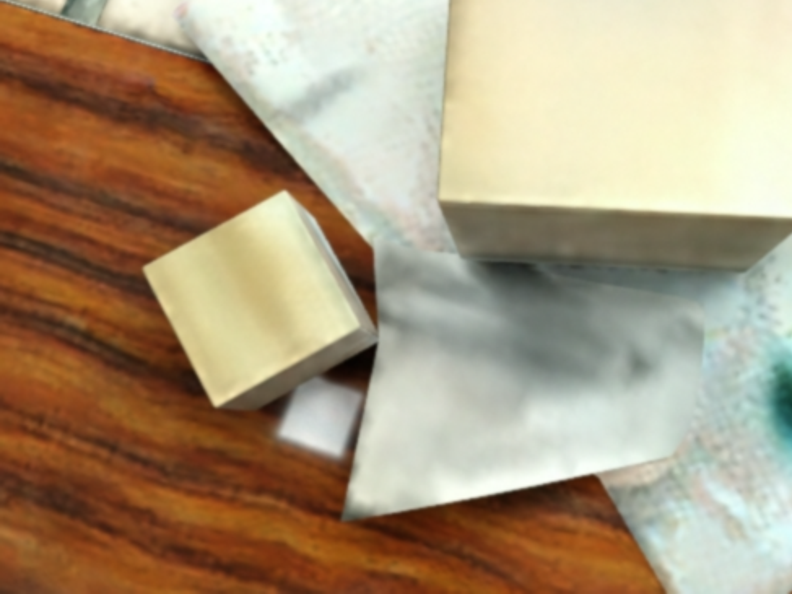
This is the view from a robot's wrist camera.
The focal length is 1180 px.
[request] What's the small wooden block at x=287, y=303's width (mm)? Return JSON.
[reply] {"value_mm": 35}
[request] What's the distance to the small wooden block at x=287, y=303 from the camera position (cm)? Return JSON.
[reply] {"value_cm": 21.5}
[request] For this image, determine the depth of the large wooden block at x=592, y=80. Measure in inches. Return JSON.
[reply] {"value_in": 7.5}
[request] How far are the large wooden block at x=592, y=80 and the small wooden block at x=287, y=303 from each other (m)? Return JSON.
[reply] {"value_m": 0.071}
